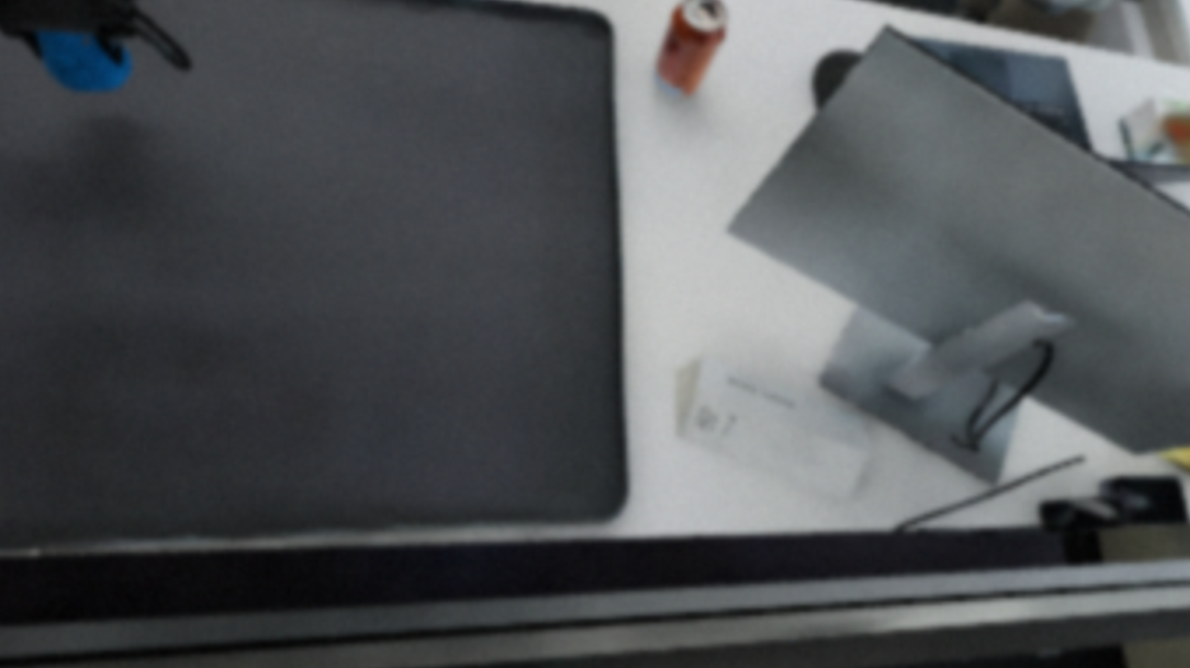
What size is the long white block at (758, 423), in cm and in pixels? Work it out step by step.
Physical span ≈ 22.6 cm
Opposite edges: (675, 390), (864, 465)
Span in the image = √((864 - 675)² + (465 - 390)²) = 203 px
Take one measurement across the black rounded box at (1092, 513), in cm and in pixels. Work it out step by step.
Physical span ≈ 10.0 cm
Opposite edges: (1039, 517), (1126, 511)
Span in the image = √((1126 - 1039)² + (517 - 511)²) = 87 px
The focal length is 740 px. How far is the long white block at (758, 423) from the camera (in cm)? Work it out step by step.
Depth = focal length × physical span / span in the image = 740 × 22.6 / 203 = 82.4 cm
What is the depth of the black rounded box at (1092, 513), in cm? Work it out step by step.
Depth = focal length × physical span / span in the image = 740 × 10.0 / 87 = 85.1 cm
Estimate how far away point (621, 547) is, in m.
1.029
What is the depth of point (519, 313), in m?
0.781
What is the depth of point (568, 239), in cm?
82.4
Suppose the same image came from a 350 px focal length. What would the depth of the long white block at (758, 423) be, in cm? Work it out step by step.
Depth = focal length × physical span / span in the image = 350 × 22.6 / 203 = 39.0 cm
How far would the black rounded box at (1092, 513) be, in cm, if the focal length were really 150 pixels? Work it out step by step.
Depth = focal length × physical span / span in the image = 150 × 10.0 / 87 = 17.2 cm
